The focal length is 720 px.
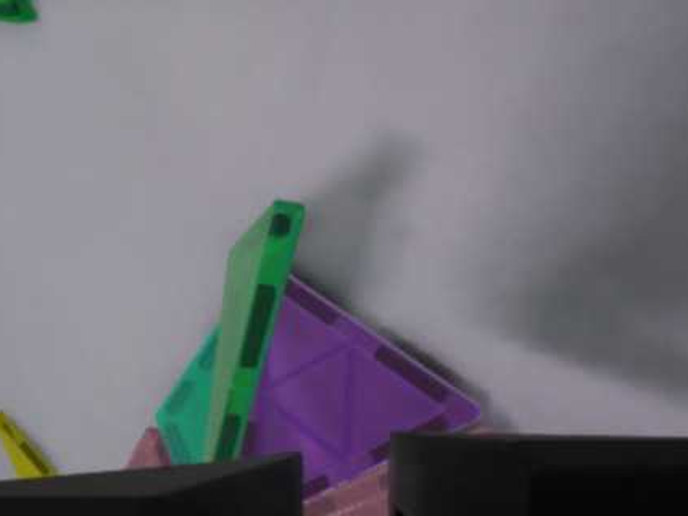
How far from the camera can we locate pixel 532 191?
0.14 meters

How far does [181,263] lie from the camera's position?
21.7cm

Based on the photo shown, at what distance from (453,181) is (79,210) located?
143 mm

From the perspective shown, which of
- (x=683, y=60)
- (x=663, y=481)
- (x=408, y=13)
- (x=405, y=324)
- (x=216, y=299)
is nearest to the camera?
(x=663, y=481)

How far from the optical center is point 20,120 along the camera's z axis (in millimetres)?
239

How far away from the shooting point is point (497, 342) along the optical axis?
15.7cm

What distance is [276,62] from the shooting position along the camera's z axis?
16.3 centimetres

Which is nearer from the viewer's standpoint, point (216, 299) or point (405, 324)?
point (405, 324)

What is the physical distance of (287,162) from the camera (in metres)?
0.17

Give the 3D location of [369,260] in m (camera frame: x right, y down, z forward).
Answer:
(0.006, 0.001, 0.170)

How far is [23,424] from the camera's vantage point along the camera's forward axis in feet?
1.15

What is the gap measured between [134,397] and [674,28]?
223 millimetres

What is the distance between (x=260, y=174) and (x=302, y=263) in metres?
0.03

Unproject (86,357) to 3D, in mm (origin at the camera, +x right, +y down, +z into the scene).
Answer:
(-100, 38, 280)

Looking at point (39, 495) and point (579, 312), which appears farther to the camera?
point (579, 312)

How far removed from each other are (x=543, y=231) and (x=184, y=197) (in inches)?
4.16

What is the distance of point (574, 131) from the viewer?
12.8 centimetres
